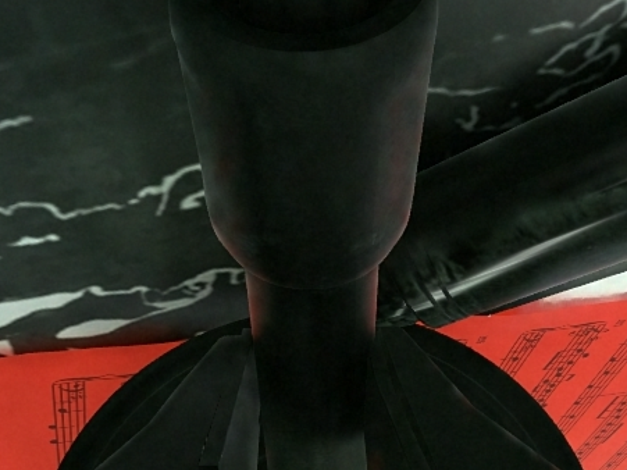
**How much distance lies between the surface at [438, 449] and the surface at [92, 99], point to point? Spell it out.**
ninety-five millimetres

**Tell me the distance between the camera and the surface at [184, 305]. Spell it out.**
two hundred twenty-eight millimetres

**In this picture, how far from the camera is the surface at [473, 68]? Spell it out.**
one hundred eighty-one millimetres

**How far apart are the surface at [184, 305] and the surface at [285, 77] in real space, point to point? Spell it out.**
one hundred forty-seven millimetres

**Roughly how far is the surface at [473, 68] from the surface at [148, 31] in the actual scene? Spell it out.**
fifty-eight millimetres

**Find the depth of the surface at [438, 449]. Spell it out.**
ninety-eight millimetres

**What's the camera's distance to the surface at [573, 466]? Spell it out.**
two hundred two millimetres

